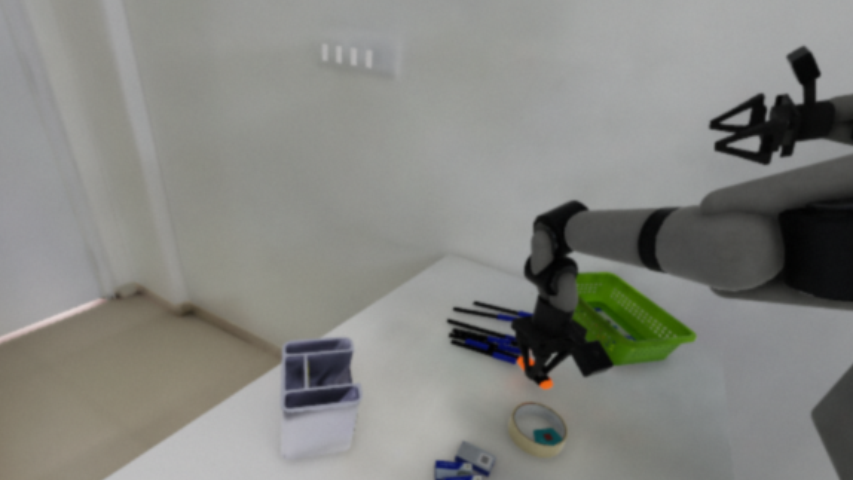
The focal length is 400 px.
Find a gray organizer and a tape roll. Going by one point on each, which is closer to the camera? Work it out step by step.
Gray organizer: at (321, 399), depth ≈ 52.7 cm
Tape roll: at (531, 427), depth ≈ 59.8 cm
Compare the depths: 52.7 < 59.8
Closer to the camera: gray organizer
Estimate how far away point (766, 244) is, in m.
0.296
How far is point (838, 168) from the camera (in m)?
0.266
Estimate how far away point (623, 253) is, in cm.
40.9
